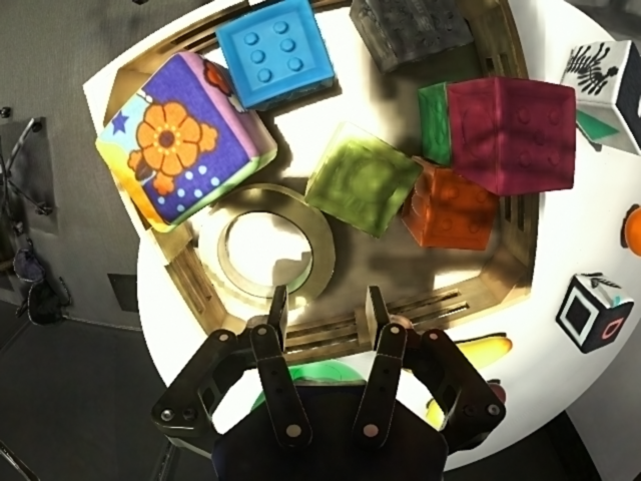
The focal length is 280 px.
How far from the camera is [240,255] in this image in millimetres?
238

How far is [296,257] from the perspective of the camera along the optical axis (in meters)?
0.238

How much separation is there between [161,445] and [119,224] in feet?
3.013

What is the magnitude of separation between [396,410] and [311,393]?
0.033 meters

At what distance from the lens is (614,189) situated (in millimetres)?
206

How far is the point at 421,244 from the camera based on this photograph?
6.88 inches

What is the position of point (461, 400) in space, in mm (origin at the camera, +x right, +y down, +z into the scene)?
(54, 61, 85)

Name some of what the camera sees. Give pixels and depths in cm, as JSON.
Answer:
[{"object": "large colourful block", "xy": [175, 167], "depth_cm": 12.9}, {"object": "pink block", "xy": [540, 152], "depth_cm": 9.8}, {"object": "yellow-green block", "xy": [348, 186], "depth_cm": 16.3}, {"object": "blue block", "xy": [280, 43], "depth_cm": 12.7}]

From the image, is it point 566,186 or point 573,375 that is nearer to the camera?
point 566,186

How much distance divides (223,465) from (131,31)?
49.94 inches

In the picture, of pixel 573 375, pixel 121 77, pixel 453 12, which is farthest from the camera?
pixel 573 375

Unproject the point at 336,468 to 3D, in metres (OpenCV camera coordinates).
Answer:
(0.005, 0.073, 0.068)

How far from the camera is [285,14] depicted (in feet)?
0.390

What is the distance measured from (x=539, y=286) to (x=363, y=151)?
0.936ft

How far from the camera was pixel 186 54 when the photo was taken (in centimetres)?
10.5

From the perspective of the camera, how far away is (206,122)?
0.394 ft

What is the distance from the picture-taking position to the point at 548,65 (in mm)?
161

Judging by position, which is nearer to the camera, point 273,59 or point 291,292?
point 273,59
